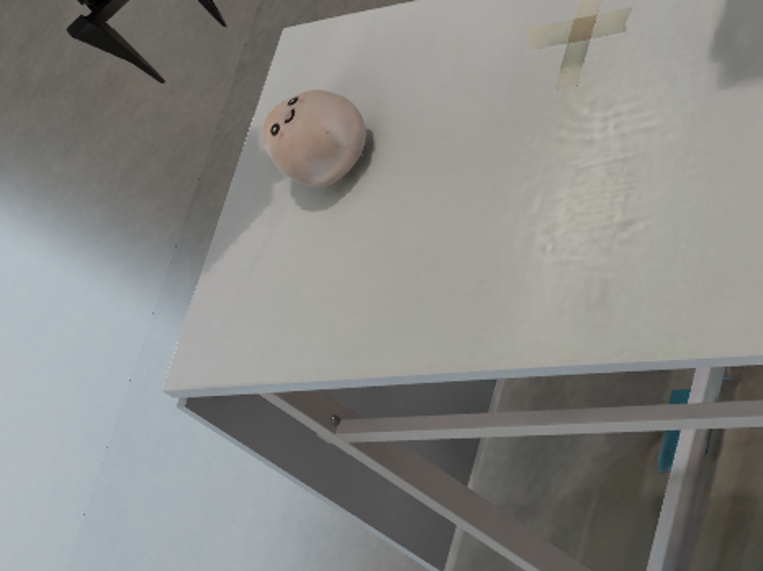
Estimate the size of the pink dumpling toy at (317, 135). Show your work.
Actual size ≈ 9.1 cm
Opposite edges: (273, 162), (359, 111)
Size in the image = √((359 − 273)² + (162 − 111)²) = 100 px
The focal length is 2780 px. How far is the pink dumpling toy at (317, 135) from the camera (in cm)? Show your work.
Distance from the camera = focal length × actual size / size in the image = 2780 × 9.1 / 100 = 253.0 cm
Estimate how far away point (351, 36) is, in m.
2.625
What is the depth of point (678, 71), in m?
2.279
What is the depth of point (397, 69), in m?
2.548
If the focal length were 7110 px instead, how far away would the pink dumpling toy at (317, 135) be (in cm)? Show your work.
Distance from the camera = focal length × actual size / size in the image = 7110 × 9.1 / 100 = 647.0 cm
